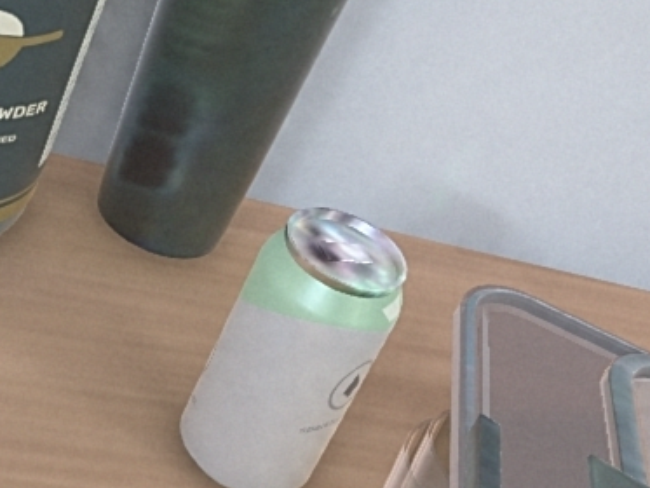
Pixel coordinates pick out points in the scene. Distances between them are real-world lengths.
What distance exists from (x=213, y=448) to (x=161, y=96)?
0.182 m

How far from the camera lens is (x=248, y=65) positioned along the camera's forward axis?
0.731 meters

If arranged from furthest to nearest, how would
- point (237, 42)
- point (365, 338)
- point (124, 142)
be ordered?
point (124, 142)
point (237, 42)
point (365, 338)

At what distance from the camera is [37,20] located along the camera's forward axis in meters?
0.659

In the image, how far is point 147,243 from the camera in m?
0.793

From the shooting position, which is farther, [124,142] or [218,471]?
[124,142]

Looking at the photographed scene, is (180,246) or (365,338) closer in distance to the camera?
(365,338)

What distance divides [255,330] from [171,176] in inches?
6.13

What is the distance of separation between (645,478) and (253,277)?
0.608ft

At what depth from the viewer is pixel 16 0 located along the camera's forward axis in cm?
64.7

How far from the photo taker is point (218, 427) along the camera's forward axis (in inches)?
26.03

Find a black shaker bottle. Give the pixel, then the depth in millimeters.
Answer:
(204,88), 739 millimeters

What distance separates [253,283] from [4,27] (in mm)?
150

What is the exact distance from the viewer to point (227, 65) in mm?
730

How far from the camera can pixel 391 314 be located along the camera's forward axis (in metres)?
0.636

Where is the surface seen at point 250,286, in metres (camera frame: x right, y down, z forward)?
(-0.031, 0.017, 0.642)

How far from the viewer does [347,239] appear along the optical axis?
2.135ft

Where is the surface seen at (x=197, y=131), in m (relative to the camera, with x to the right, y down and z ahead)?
(-0.061, -0.054, 0.752)

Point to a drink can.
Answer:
(333, 286)
